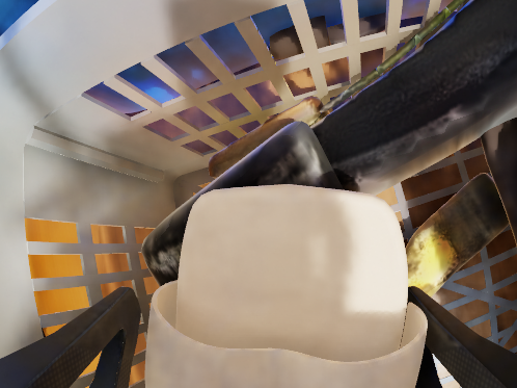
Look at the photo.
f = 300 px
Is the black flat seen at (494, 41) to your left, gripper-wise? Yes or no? no
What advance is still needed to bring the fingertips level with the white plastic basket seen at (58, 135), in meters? It's 0.035 meters.
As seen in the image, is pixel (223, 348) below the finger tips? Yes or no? Yes.
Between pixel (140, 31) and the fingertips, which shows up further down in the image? The fingertips are further down in the image.
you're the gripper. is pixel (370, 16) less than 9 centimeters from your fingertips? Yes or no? no
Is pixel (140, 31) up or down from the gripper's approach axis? In the tool frame, pointing straight at pixel (140, 31) requires the gripper to move up.
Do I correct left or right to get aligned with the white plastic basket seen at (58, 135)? It's left for the white plastic basket seen at (58, 135).
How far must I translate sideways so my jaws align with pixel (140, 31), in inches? 1.4 inches to the left or so.
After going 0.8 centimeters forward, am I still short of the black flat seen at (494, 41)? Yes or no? yes
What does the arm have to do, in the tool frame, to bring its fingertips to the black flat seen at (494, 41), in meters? In the gripper frame, the offset from the fingertips to the black flat seen at (494, 41) is 0.071 meters to the right, 0.087 meters up and 0.018 meters forward.
